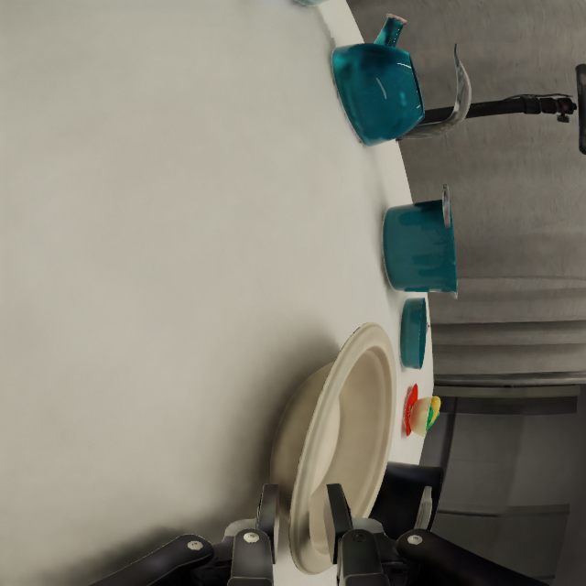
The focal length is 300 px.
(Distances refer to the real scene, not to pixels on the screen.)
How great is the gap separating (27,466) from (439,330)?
3.929 ft

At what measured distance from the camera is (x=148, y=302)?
0.087m

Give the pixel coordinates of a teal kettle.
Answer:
(389, 113)

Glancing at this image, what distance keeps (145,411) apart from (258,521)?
59mm

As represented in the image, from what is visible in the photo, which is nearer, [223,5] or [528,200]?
[223,5]

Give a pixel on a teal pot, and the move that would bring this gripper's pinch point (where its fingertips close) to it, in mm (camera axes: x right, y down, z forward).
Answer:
(412, 256), offset (123, -137, 179)

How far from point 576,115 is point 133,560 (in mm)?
965

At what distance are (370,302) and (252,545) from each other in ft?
0.776

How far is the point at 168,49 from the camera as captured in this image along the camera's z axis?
8.3 centimetres

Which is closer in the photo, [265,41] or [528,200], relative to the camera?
[265,41]

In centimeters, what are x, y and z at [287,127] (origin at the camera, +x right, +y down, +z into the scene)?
(-0.3, -9.9, 15.8)

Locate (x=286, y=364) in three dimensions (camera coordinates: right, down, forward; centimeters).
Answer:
(-0.4, 3.8, 15.3)

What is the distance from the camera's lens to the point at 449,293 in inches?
34.66

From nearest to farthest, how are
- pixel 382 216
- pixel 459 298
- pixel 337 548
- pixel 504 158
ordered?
pixel 337 548
pixel 382 216
pixel 504 158
pixel 459 298

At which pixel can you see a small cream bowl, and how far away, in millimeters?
(422, 405), 457 millimeters

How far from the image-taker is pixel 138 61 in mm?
73

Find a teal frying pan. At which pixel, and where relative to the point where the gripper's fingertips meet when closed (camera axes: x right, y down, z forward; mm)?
[417, 312], offset (172, -71, 279)

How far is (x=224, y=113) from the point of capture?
11.3cm

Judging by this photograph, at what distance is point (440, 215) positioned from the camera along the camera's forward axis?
280mm

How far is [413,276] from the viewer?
306mm

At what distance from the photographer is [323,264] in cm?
19.2
